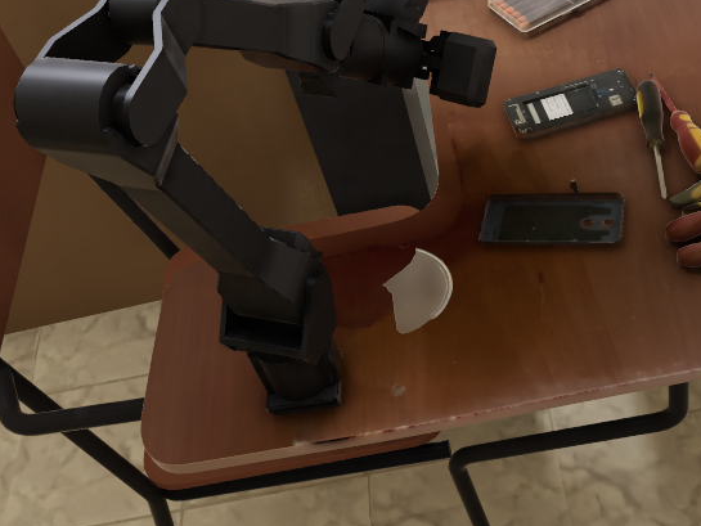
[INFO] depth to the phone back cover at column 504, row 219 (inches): 40.8
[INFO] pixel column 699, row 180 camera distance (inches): 39.8
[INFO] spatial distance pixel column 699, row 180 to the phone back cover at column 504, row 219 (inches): 7.9
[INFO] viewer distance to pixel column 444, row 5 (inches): 52.2
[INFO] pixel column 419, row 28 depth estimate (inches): 38.3
